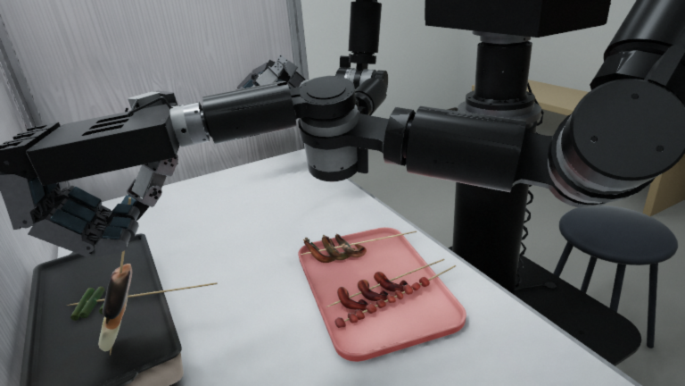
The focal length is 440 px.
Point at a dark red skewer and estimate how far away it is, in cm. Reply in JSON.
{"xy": [378, 277], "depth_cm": 75.5}
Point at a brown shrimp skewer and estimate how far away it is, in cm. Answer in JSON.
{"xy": [318, 255], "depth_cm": 83.5}
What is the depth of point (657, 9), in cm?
34.2
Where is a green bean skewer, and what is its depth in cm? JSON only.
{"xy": [86, 308], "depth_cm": 66.2}
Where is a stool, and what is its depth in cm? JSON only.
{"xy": [656, 241], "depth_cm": 129.0}
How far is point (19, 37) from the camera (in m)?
0.985
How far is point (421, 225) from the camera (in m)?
2.322
